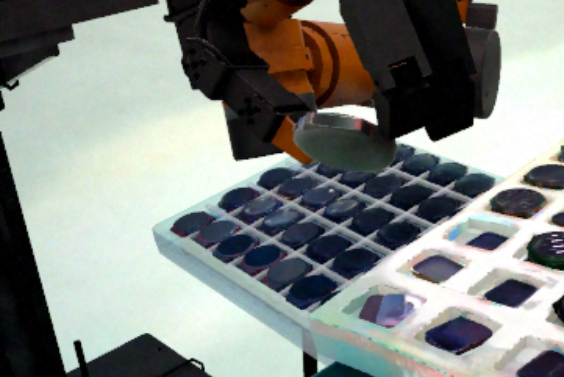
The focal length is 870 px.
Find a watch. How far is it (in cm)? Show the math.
Pixel: (352, 135)
Endpoints: (294, 135), (396, 149)
Size in pixels = sqrt((396 - 294)**2 + (149 - 135)**2) = 103 px
Physical size ~ 5.3 cm
Distance = focal length * physical size / size in pixels = 870 * 5.3 / 103 = 44.8 cm
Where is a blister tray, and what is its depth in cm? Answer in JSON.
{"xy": [280, 310], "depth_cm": 101.6}
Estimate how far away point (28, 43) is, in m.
0.782
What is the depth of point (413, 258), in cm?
81.1
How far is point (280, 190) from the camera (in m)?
1.264
